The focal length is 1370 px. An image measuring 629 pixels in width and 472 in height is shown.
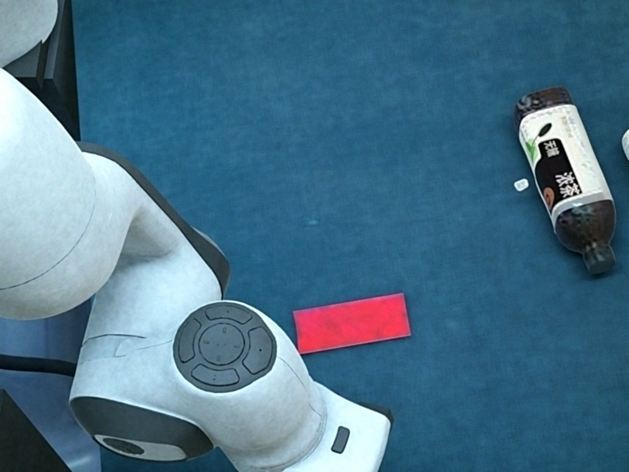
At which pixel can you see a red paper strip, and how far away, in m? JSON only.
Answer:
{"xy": [354, 325], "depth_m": 1.334}

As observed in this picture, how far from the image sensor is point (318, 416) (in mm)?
1038

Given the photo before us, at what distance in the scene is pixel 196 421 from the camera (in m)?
0.978

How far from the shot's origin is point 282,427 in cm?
98.6

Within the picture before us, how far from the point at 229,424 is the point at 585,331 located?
1.566 ft

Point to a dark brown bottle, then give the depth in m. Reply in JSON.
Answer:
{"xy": [583, 183], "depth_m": 1.320}

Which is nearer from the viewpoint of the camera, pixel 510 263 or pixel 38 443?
pixel 510 263

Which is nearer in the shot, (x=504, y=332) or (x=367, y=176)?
(x=504, y=332)

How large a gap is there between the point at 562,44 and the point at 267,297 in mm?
423

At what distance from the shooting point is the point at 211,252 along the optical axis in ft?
3.445

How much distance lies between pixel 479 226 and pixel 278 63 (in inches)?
11.48

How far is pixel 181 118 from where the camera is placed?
1.461 metres

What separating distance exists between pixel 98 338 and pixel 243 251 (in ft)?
1.266

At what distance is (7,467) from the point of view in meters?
1.353

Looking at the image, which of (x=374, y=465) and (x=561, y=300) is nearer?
(x=374, y=465)

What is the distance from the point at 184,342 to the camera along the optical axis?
94.9cm

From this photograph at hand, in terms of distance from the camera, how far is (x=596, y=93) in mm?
1432

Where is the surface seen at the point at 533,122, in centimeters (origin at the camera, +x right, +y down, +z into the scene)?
(21.7, -11.3, 135.6)

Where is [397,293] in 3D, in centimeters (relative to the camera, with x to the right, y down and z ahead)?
(8.2, 5.7, 134.9)
